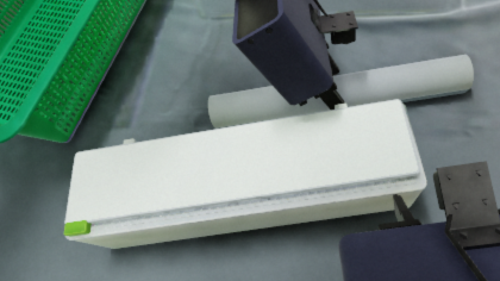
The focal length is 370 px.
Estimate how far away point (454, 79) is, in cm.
40.0
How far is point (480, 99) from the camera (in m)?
0.424
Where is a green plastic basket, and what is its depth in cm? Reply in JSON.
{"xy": [25, 73], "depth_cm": 53.8}
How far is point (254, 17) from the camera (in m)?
0.285
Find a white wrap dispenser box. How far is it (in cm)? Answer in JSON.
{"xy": [217, 195], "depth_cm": 33.7}
